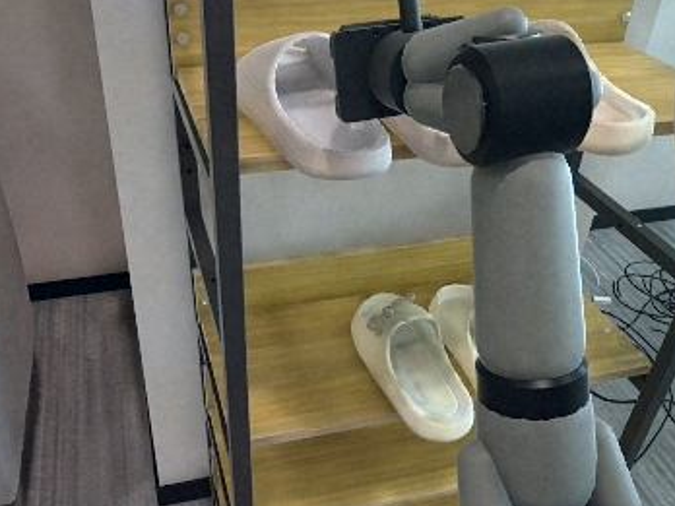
Can I get the width of the cream slipper near x=425, y=373?
[A] 0.023 m
[B] 0.048 m
[C] 0.097 m
Answer:
C
